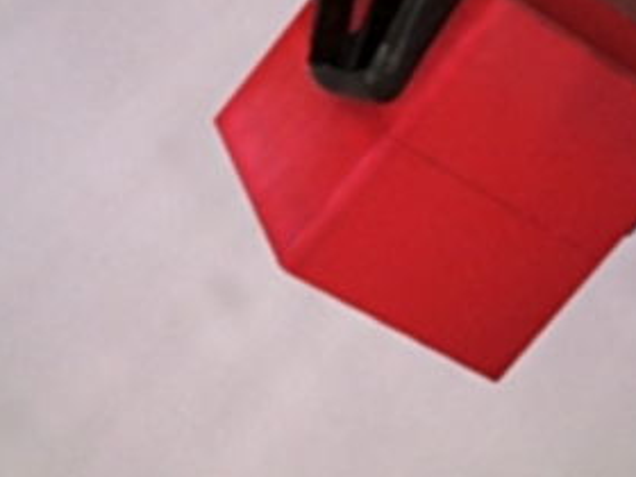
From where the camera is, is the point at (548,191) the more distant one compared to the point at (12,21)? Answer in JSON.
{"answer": false}
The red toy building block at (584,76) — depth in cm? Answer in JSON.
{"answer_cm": 22.7}
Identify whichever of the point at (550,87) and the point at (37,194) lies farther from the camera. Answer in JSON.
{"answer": "point at (37,194)"}
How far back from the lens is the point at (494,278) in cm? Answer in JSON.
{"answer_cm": 23.9}
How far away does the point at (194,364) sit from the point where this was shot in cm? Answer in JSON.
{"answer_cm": 41.1}
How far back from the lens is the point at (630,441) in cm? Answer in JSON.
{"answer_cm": 39.6}
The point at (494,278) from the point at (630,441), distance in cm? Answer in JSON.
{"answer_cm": 16.5}
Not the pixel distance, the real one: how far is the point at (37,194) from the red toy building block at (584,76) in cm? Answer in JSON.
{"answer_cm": 21.9}
